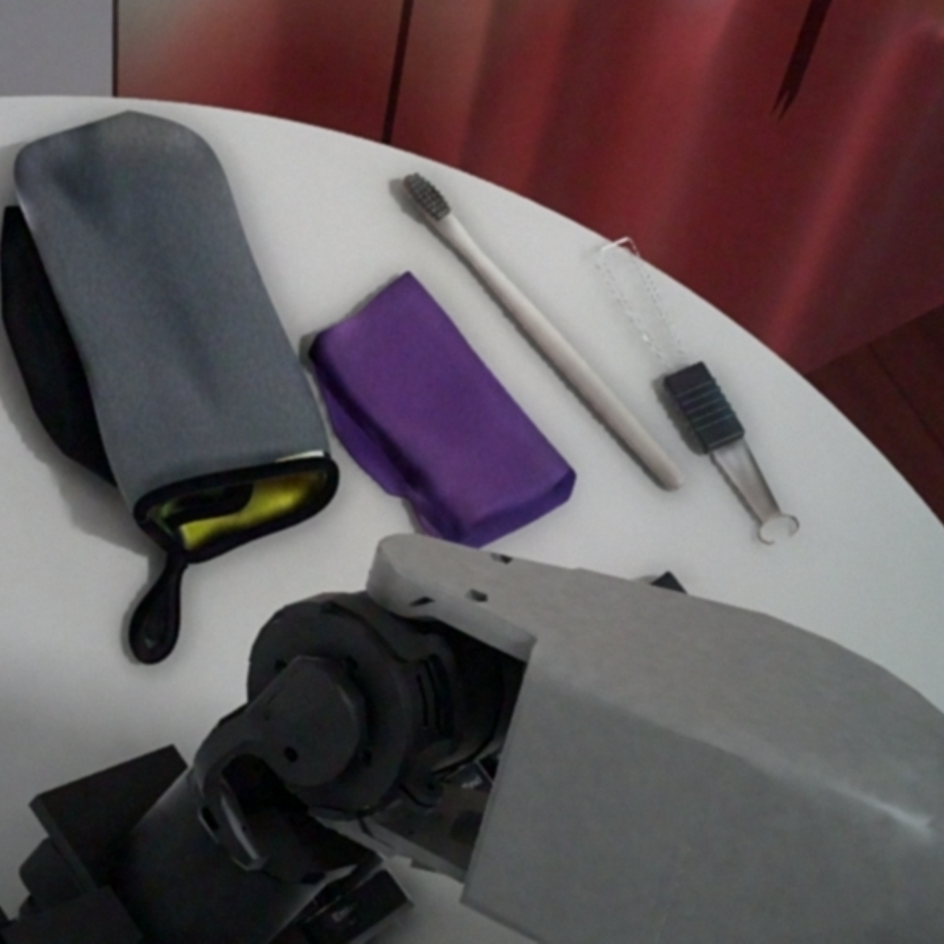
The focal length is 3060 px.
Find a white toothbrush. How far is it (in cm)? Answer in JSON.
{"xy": [643, 444], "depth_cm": 118.6}
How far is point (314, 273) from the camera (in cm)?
121.8
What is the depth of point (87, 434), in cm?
116.2
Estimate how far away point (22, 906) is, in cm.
99.7
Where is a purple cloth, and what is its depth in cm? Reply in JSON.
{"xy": [420, 395], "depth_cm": 118.3}
